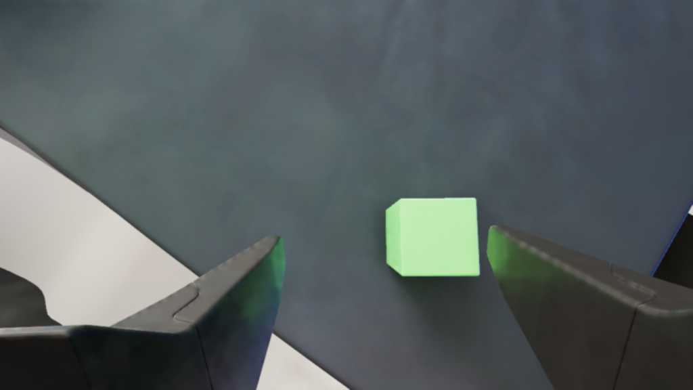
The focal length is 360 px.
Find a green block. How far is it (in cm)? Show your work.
Pixel: (451, 248)
Endpoints: (432, 198), (433, 276)
Span in the image = √((433 − 432)² + (276 − 198)²) = 78 px
True span ≈ 2.8 cm
Depth = focal length × true span / span in the image = 360 × 2.8 / 78 = 12.9 cm
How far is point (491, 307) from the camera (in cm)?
18.8
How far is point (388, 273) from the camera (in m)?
0.19
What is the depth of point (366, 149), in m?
0.20
